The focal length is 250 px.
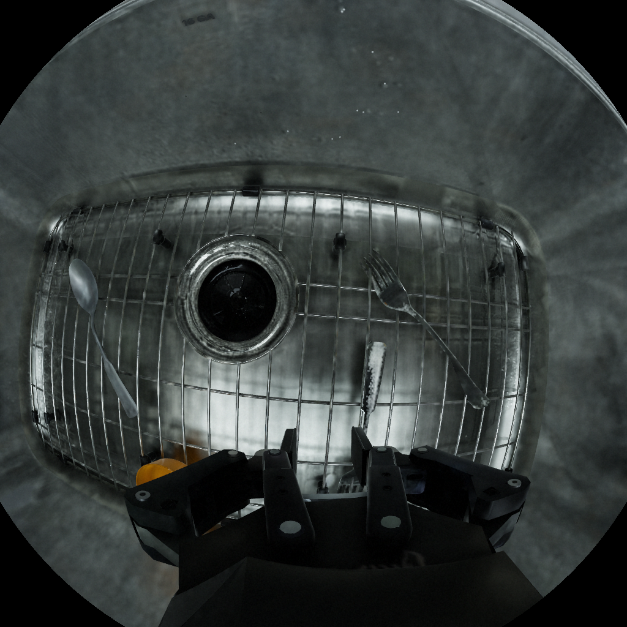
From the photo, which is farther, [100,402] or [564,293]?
[100,402]

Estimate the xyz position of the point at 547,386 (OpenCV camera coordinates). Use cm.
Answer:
(26.6, 8.3, 19.0)

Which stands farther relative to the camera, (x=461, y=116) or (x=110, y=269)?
(x=110, y=269)

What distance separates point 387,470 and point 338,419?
16.0cm

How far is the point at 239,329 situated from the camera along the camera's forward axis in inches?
9.91

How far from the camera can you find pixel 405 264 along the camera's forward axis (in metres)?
0.245

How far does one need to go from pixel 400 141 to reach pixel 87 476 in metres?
0.517

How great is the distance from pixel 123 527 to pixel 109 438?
0.370ft

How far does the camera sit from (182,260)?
24.2 cm

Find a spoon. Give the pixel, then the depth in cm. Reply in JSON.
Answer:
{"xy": [86, 294], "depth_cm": 20.3}

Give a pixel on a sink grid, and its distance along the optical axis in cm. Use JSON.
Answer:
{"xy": [339, 244], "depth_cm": 21.6}

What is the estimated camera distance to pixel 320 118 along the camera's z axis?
15.2 cm

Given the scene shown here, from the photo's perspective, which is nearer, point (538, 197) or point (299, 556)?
point (299, 556)

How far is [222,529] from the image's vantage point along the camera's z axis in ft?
0.162

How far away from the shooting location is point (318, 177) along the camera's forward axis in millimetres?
226

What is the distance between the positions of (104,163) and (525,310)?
0.513 metres

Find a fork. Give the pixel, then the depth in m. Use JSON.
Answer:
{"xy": [373, 385], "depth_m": 0.205}

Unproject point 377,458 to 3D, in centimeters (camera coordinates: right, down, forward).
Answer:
(2.7, 6.2, 9.3)

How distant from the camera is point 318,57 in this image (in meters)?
0.097

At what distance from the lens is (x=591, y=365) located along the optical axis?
133mm
